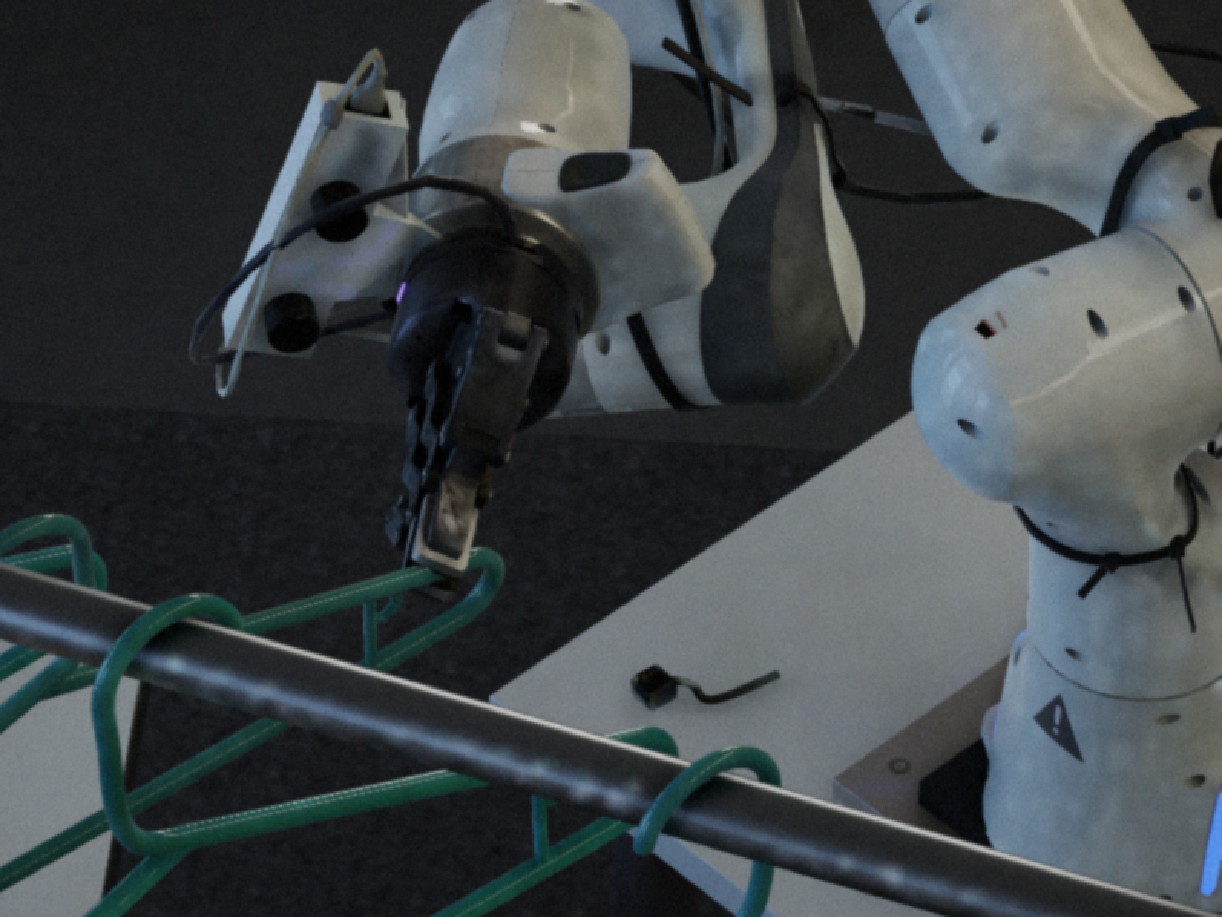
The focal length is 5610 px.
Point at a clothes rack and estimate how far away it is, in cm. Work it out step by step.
Position in the image: (715, 804)
Edge pixels: (940, 915), (962, 840)
Span in the image = √((962 − 940)² + (915 − 840)²) = 78 px
True span ≈ 2.5 cm
Depth = focal length × true span / span in the image = 5610 × 2.5 / 78 = 179.8 cm
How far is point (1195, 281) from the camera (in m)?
2.636
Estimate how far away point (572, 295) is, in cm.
227.9
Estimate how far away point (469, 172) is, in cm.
229.6
